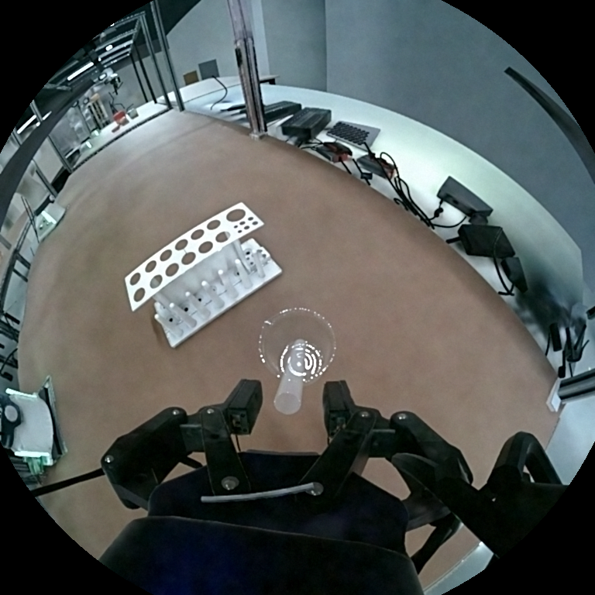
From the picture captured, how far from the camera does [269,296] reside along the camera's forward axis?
365mm

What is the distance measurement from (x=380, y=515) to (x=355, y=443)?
3.3 cm

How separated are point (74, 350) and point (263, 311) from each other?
464 mm

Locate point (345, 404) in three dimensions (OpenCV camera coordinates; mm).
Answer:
(28, 62, 121)

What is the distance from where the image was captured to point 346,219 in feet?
1.44

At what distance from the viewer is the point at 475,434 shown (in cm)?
23.2

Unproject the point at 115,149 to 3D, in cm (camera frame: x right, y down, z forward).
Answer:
(-128.0, -103.5, 98.6)

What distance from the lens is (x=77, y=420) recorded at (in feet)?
0.84

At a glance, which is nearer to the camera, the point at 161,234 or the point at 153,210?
the point at 161,234

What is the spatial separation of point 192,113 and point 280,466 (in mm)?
1715

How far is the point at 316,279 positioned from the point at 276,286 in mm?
66

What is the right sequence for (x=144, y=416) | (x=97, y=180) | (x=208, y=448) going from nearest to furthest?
1. (x=208, y=448)
2. (x=144, y=416)
3. (x=97, y=180)

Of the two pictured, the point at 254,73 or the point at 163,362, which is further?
the point at 254,73

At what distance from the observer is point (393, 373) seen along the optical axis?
29.5 centimetres

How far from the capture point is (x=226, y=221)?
0.32 m

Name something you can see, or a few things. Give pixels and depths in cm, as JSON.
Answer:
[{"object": "translucent test tube", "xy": [290, 404], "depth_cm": 15.5}, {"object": "black adapter", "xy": [511, 264], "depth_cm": 34.3}, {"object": "keyboard", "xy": [338, 129], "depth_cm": 64.9}, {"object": "white test tube rack", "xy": [188, 280], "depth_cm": 34.1}]

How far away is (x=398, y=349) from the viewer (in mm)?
311

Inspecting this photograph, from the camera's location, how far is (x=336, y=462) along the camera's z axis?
0.207ft
